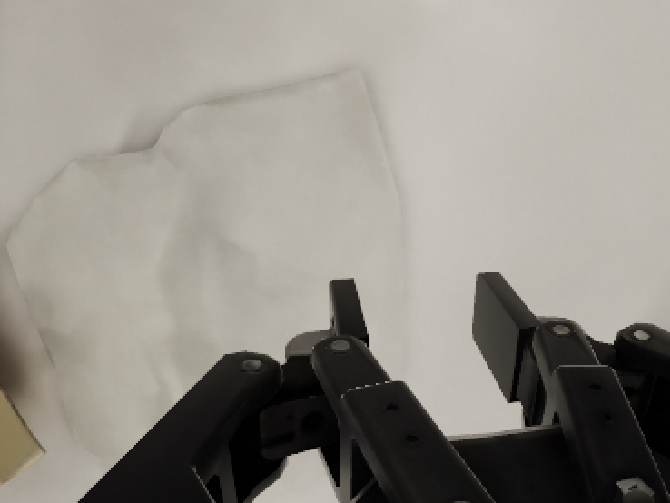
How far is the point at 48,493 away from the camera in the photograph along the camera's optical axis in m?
0.32

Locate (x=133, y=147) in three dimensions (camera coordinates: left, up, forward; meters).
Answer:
(0.089, 0.046, 0.254)

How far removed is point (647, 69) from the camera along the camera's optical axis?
0.26 meters

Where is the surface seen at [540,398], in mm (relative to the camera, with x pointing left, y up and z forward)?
(-46, -33, 128)

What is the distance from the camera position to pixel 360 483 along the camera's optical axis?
104 mm

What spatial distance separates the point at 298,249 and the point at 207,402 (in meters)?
0.17

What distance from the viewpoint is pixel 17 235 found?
0.849ft

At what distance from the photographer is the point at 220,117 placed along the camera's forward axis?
9.84 inches

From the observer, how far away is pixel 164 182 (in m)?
0.26

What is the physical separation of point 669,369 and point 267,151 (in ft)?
0.62

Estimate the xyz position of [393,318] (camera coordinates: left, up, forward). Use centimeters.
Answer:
(-2.9, -3.3, 29.5)

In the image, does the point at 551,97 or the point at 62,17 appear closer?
the point at 62,17

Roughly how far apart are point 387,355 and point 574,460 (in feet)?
0.71

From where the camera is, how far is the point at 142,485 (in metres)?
0.08

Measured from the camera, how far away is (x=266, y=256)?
27.7 cm

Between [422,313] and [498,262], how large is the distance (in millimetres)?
46

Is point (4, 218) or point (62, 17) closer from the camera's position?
point (62, 17)

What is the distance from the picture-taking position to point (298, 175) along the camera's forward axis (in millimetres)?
263

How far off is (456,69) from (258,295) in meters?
0.14

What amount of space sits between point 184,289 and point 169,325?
2.2 centimetres
